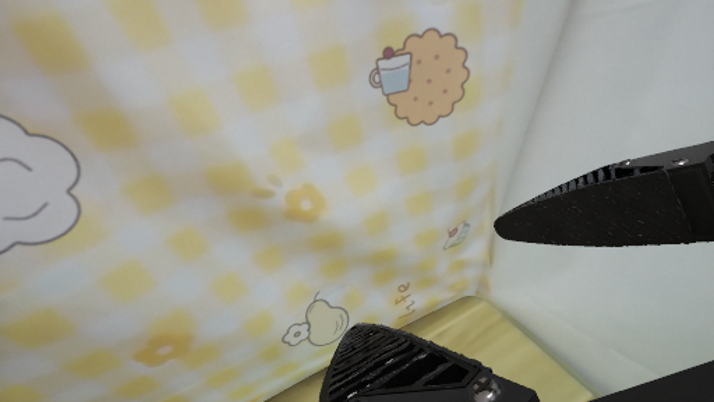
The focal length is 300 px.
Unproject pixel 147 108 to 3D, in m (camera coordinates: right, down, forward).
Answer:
(-0.114, -0.050, 0.164)

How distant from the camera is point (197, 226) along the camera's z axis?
20.7 centimetres

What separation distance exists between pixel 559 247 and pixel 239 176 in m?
0.29

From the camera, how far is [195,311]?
22.2 centimetres

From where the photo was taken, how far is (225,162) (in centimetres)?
19.2

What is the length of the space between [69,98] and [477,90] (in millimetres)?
247

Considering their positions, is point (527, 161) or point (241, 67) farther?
point (527, 161)

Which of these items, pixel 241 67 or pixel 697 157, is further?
pixel 241 67

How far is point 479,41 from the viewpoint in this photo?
7.91 inches

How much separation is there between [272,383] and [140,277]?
193 millimetres

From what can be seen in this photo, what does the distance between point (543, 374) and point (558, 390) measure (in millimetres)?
17

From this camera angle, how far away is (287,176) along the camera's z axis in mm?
212

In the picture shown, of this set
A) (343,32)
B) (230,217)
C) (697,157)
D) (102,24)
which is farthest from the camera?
(230,217)

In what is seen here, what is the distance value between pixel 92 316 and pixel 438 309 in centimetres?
35.0

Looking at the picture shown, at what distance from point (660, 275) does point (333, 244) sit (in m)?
0.25

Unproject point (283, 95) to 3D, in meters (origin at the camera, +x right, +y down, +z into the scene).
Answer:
(-0.046, -0.067, 0.190)

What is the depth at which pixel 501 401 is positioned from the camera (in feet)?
0.15

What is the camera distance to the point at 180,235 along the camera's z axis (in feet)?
0.67

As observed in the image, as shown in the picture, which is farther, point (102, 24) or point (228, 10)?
point (228, 10)

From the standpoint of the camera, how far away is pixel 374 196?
9.99 inches

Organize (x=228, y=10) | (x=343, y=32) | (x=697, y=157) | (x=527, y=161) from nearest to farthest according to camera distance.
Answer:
1. (x=697, y=157)
2. (x=228, y=10)
3. (x=343, y=32)
4. (x=527, y=161)

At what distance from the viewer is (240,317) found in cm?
24.6

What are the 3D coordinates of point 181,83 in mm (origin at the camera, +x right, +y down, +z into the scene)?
(-95, -64, 164)
